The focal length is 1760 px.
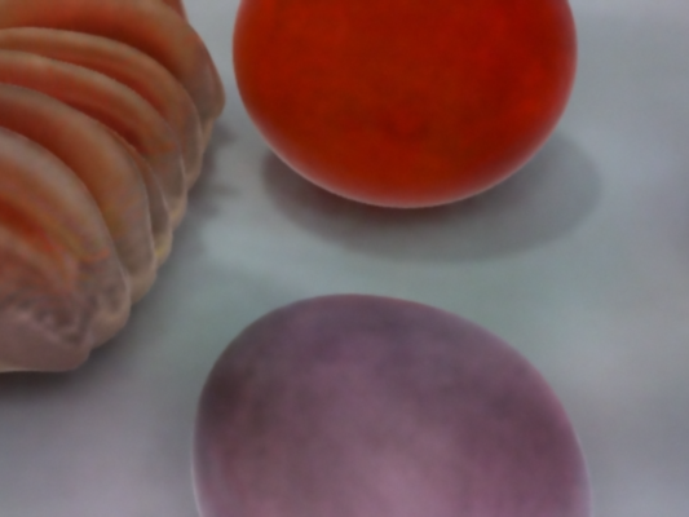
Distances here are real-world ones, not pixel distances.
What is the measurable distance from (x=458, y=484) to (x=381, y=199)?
159 millimetres

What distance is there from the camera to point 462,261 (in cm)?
42.5

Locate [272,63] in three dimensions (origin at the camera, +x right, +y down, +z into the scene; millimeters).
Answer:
(-17, -46, 413)

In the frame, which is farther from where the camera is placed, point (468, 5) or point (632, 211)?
point (632, 211)

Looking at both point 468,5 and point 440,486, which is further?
point 468,5

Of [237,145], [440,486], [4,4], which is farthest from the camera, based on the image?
[237,145]

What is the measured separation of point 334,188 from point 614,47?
5.44 inches

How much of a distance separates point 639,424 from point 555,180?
102 millimetres

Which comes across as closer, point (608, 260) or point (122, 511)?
point (122, 511)

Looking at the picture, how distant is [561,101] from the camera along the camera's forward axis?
1.401ft

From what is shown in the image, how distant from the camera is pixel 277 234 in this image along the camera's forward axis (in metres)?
0.43

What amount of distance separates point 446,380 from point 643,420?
0.11 meters

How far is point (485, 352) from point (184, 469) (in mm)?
92

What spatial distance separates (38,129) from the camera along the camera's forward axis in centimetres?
37.0

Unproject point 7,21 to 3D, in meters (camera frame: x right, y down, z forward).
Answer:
(-0.083, -0.058, 0.433)

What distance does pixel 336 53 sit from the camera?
0.40 meters

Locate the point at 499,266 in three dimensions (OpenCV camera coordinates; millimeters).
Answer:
(37, 2, 424)

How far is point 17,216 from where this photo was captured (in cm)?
35.8

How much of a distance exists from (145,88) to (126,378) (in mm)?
74

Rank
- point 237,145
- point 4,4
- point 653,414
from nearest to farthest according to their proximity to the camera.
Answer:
point 653,414, point 4,4, point 237,145

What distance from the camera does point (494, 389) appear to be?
0.28m

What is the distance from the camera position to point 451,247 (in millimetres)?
430

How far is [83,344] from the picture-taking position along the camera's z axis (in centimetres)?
36.7
